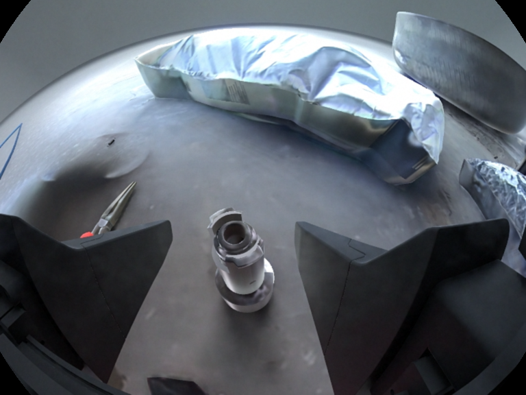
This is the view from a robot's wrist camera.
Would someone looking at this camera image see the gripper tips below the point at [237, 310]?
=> no
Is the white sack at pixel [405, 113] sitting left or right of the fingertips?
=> right
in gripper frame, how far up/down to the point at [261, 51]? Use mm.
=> 199 up
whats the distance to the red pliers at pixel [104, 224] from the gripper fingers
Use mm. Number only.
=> 194
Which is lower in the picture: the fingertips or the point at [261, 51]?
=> the fingertips
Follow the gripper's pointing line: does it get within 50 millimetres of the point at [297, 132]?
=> no
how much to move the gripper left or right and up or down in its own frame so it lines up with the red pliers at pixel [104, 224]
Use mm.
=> 167 to the left, then 38 down
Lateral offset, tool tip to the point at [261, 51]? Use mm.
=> 13 to the right
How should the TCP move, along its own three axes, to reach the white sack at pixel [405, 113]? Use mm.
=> 172 to the right, then 84 up, then 112 forward
